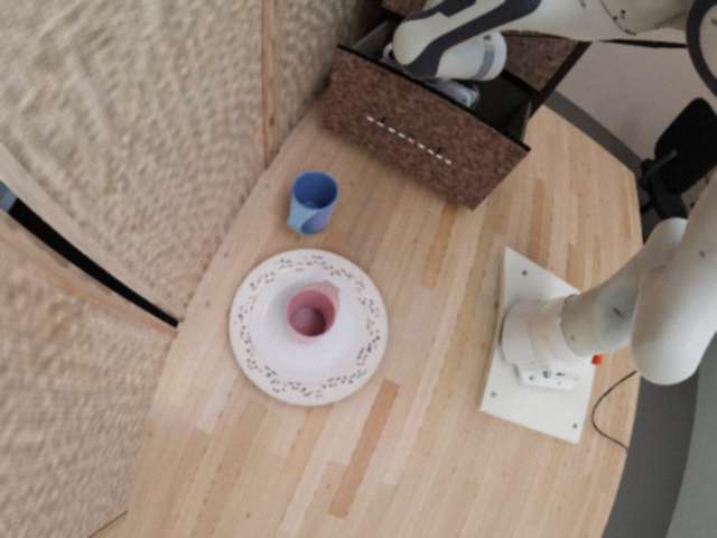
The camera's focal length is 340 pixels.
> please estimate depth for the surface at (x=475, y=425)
57.3 cm.
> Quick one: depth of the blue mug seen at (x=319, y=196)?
63.5 cm.
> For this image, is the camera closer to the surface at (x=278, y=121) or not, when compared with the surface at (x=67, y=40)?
No.
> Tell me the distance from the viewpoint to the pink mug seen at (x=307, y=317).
57.2 cm.
